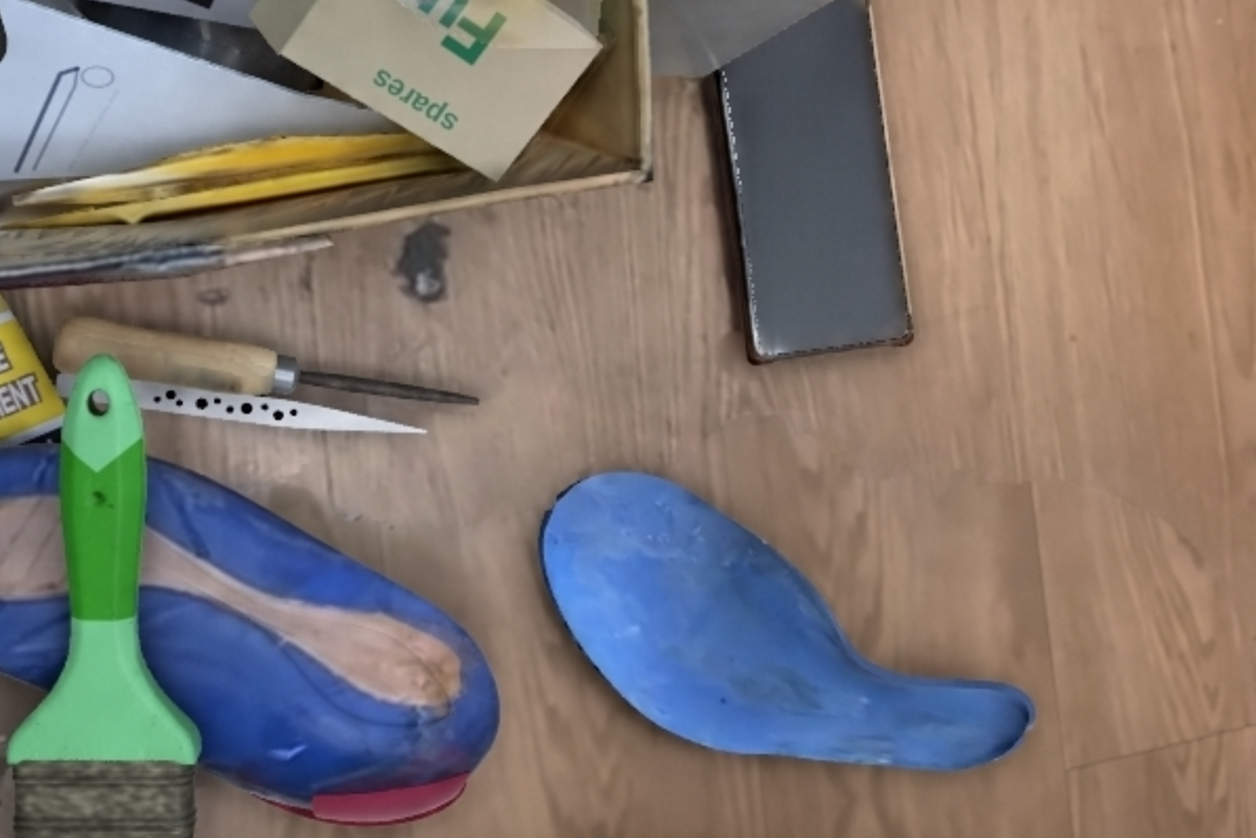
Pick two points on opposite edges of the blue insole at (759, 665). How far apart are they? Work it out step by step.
Real span ≈ 8.2 cm
Opposite edges: (711, 747), (810, 582)
Span in pixels = √((810 − 711)² + (747 − 582)²) = 192 px
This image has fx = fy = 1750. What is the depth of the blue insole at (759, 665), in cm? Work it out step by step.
Distance from the camera = focal length × real span ÷ span in pixels = 1750 × 8.2 ÷ 192 = 74.7 cm
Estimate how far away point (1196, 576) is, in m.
0.861
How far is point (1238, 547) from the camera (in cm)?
87.2
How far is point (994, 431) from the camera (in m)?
0.823
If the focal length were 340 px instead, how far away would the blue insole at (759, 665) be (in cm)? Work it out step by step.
Distance from the camera = focal length × real span ÷ span in pixels = 340 × 8.2 ÷ 192 = 14.5 cm
